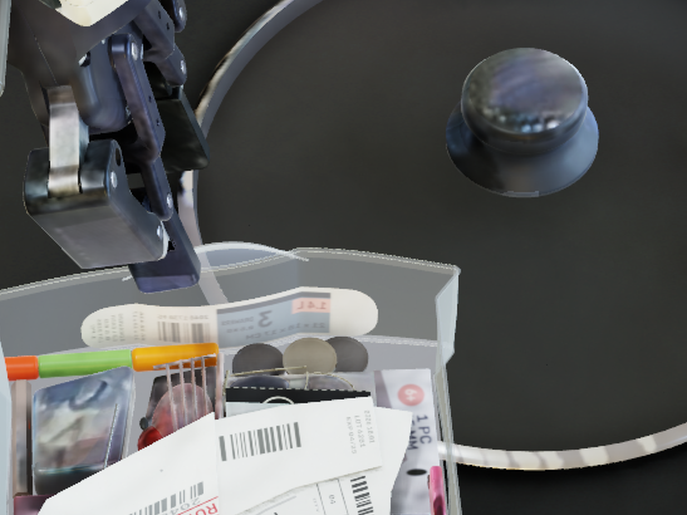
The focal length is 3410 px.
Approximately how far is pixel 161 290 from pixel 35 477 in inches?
2.97

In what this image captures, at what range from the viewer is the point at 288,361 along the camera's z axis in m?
1.171

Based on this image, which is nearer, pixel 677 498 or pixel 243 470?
pixel 243 470

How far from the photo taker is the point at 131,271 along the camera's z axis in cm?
111.7

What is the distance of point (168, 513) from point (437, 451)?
0.312ft

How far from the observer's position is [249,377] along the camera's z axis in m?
1.156

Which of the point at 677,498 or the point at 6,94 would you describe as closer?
the point at 677,498

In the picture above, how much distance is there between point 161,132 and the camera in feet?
3.522

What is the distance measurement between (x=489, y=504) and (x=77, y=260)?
26.5 centimetres

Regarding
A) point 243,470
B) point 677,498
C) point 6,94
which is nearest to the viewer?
point 243,470

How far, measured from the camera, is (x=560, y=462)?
1.277m

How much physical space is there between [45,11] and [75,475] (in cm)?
19.1

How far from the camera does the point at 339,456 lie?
112.4 cm

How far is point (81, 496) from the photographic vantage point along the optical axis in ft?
3.686

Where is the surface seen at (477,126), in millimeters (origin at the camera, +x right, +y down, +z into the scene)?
(52, -51, 1315)

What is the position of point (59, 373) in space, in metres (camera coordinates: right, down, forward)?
(-0.097, 0.040, 1.165)

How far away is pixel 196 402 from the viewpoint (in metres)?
1.147
